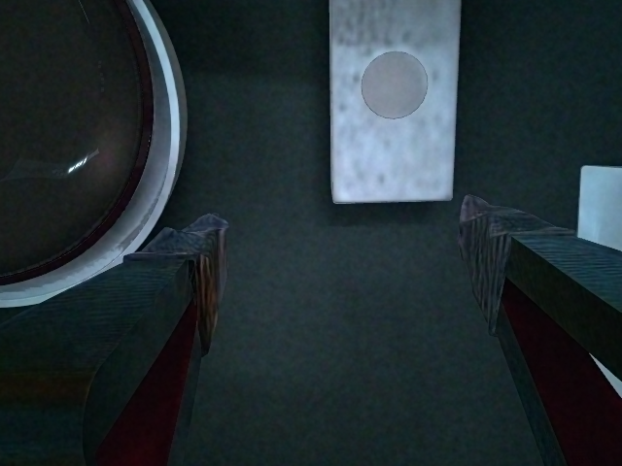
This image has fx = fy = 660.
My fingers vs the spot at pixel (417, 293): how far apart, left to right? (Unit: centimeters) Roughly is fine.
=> 3 centimeters right
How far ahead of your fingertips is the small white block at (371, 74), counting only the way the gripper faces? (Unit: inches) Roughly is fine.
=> 2 inches
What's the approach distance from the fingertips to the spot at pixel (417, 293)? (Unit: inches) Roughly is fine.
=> 2 inches
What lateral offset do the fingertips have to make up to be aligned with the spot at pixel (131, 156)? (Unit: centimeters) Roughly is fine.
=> 6 centimeters left
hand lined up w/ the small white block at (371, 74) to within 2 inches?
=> yep
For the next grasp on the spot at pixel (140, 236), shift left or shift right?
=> left
